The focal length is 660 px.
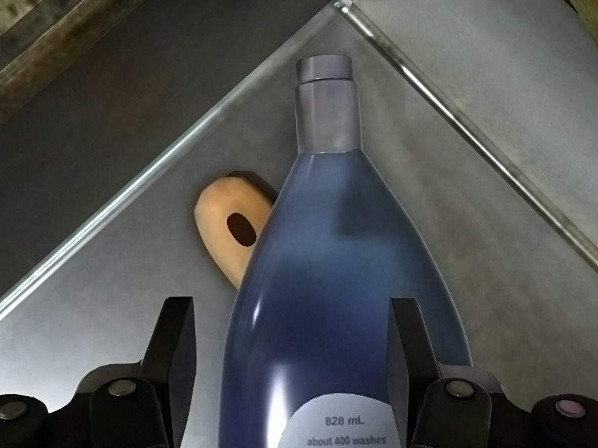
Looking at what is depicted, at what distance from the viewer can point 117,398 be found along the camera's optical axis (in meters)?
0.120

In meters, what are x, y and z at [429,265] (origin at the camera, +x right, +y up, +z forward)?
(0.052, -0.017, 0.267)

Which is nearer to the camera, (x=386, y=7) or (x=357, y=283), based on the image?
(x=357, y=283)

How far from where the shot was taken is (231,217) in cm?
32.0

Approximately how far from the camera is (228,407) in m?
0.269

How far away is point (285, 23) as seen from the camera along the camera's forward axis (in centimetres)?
31.0

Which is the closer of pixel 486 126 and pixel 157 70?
pixel 157 70

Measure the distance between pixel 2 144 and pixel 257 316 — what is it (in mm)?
114

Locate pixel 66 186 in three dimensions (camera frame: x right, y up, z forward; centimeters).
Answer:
(-9.6, 1.5, 27.3)

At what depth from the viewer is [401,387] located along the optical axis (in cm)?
14.4

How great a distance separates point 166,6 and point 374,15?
0.454 feet

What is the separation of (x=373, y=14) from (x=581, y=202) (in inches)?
5.20

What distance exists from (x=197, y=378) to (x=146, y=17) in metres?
0.181

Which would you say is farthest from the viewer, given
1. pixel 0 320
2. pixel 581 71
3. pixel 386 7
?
pixel 0 320

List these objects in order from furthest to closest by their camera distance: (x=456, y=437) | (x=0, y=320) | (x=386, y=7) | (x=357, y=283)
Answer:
(x=0, y=320) → (x=386, y=7) → (x=357, y=283) → (x=456, y=437)

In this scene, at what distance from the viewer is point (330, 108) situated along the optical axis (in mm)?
273

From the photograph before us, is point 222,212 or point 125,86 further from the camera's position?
point 222,212

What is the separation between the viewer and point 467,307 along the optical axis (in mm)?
328

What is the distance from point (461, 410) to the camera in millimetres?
117

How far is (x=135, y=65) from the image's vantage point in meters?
0.233

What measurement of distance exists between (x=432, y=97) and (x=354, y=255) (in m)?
0.113

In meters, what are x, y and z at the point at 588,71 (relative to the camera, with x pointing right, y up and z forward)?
(0.094, 0.050, 0.216)

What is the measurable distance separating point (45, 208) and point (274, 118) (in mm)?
120
